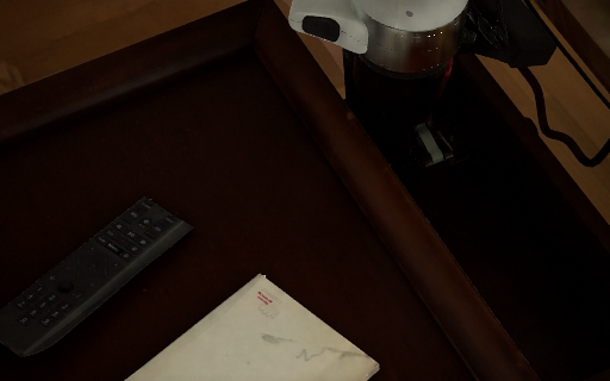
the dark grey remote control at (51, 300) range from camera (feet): 4.9
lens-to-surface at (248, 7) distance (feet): 5.5
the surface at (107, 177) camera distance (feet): 5.2
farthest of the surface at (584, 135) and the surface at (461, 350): surface at (584, 135)
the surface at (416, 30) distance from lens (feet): 4.9
